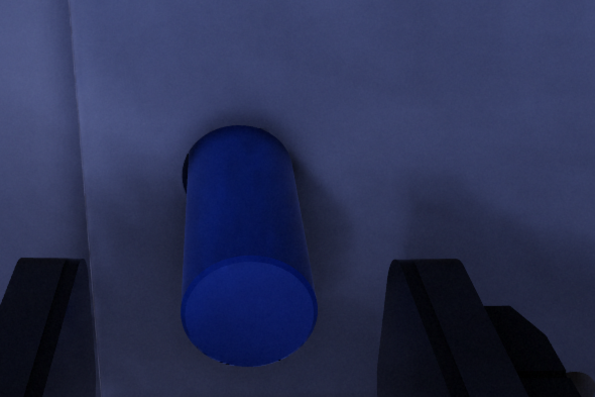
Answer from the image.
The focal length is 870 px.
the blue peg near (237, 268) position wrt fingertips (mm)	0 to the left; 7 up; 7 forward
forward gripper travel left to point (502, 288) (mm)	43
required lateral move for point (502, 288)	right
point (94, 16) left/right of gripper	left
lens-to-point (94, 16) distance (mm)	121
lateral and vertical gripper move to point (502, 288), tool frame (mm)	45 to the right; 21 down
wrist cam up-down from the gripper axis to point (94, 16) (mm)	25 up
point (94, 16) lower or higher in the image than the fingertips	higher
